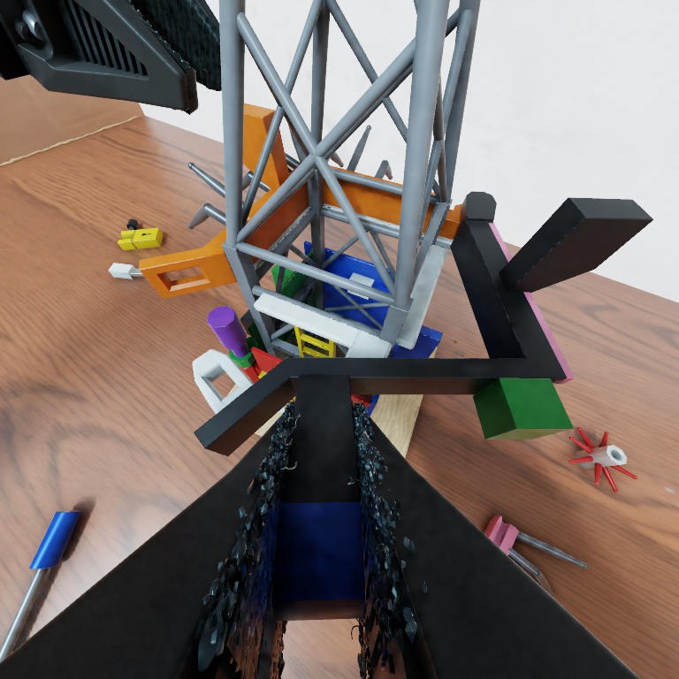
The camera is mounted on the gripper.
I'm trying to tell which is farther from the camera, the pylon near 430,32 or the spinner near 593,457. Reply in plain English.
Comparing the spinner near 593,457 and the pylon near 430,32, the more distant object is the spinner.
For this image, determine the depth of the pink spiked bar near 507,531. Use centimetres. Reply in plain English.
The distance from the camera to the pink spiked bar near 507,531 is 21.7 centimetres.
Less than 20 centimetres between the lens and the purple peg near 226,325? Yes or no?
Yes.
Would you say the surface at 105,62 or the surface at 198,302 is farther from the camera? Reply in plain English.
Out of the surface at 105,62 and the surface at 198,302, the one further from the camera is the surface at 198,302.
Is the surface at 335,450 further back in the scene than the surface at 297,296? Yes or no?
No.
camera to the surface at 143,335 distance pls
Use centimetres. Reply in plain English.
From the look of it, the surface at 143,335 is 32.3 centimetres from the camera.
Does the surface at 582,367 appear closer to the camera than the surface at 83,469 in this picture? Yes or no?
No.
Using depth, how far is the pink spiked bar near 507,531 from the purple peg near 226,325? Use centimetres. Reply in plain English.
As the crow flies, the pink spiked bar near 507,531 to the purple peg near 226,325 is 27.9 centimetres.
